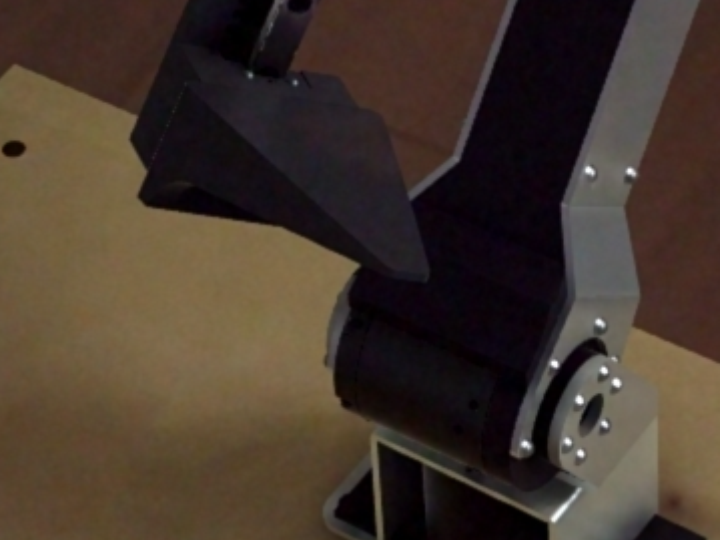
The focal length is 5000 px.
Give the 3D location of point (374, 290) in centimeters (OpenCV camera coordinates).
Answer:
(0.4, 0.6, 145.3)

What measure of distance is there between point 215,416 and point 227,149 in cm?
52.0

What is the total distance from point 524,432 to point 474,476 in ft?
0.21

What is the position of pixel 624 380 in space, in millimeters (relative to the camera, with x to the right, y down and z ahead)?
(78, 32, 1470)

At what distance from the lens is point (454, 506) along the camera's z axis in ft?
4.97

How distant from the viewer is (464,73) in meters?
2.81

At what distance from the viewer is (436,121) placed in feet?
9.15

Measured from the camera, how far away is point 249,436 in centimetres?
159.3

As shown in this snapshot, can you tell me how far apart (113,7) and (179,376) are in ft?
4.17

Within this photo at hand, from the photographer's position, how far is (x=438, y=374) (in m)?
1.45

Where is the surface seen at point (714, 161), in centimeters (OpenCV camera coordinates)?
(19.5, -6.0, 275.5)

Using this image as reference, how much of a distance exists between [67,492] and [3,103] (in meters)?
0.18

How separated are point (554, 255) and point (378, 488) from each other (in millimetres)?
128

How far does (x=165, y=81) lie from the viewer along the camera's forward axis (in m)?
1.12

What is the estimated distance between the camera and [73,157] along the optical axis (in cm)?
168.4

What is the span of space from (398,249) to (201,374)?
0.56 metres

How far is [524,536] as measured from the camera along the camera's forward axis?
1.51m

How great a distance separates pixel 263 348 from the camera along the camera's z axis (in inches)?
63.75
